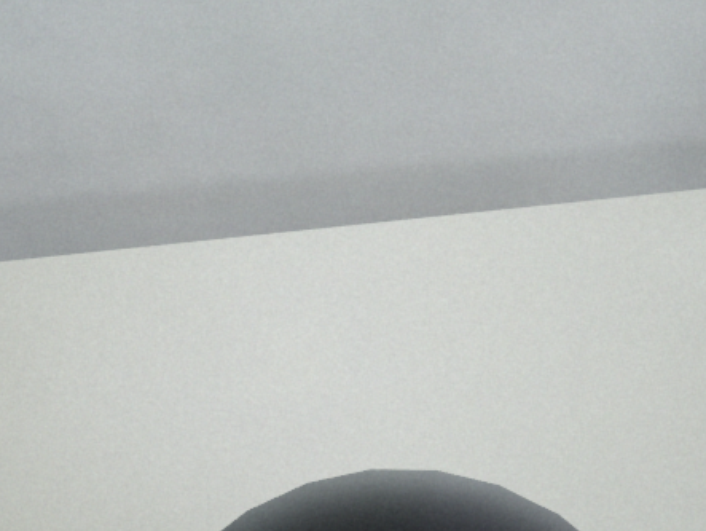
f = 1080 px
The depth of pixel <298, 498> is 8 centimetres.
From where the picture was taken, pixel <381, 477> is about 8 centimetres away.
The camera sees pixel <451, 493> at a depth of 8 centimetres.
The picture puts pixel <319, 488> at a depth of 8 centimetres.
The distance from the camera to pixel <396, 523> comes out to 7 centimetres.
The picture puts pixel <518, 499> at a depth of 8 centimetres.
